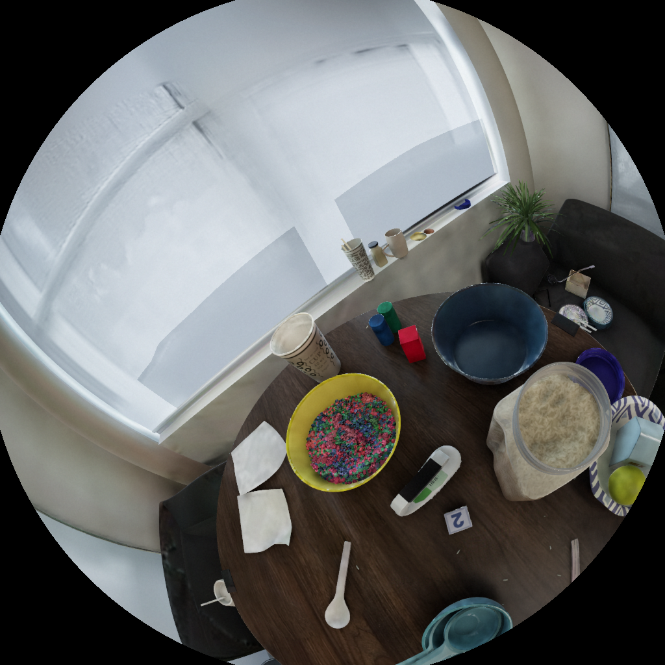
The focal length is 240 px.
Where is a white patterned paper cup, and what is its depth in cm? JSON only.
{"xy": [321, 364], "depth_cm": 41.3}
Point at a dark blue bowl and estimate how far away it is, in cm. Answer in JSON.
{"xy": [475, 323], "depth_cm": 35.7}
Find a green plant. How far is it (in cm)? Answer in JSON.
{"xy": [528, 232], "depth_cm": 87.1}
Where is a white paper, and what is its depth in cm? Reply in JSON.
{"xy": [260, 448], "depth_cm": 42.4}
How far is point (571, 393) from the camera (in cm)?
12.8
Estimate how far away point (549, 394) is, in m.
0.14
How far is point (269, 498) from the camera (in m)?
0.34
